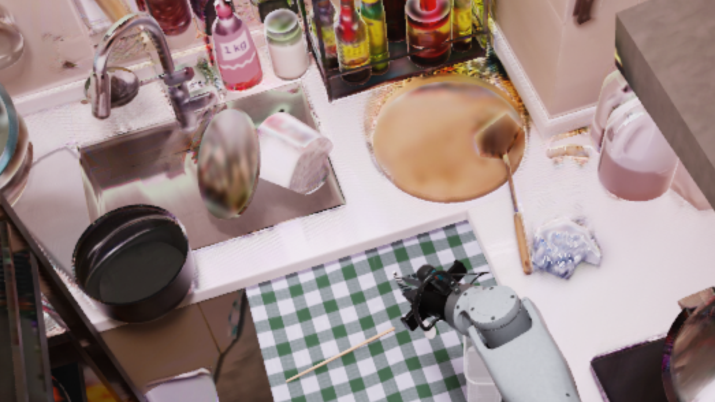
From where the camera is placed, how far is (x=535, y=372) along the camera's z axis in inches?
50.50

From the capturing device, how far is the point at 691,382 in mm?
1513

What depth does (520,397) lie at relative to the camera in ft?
4.181

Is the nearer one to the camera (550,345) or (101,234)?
(550,345)

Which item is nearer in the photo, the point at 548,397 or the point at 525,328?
the point at 548,397

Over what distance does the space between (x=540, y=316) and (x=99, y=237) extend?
97.1 cm

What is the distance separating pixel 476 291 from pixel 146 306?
2.291 feet

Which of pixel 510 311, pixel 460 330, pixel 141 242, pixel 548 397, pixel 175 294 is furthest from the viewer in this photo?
pixel 141 242

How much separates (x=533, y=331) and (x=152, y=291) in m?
0.884

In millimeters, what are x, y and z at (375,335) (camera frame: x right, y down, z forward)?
(36, 270, 1865)

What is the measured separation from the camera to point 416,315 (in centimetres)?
143.8

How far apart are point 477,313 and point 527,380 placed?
137 millimetres

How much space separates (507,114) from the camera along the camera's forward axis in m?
2.069

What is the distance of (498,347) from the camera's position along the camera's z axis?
134.1cm

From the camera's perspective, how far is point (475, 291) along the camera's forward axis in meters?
1.429

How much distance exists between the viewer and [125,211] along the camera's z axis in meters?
1.903

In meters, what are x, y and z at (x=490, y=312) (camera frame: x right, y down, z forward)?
(0.194, 0.163, 1.365)
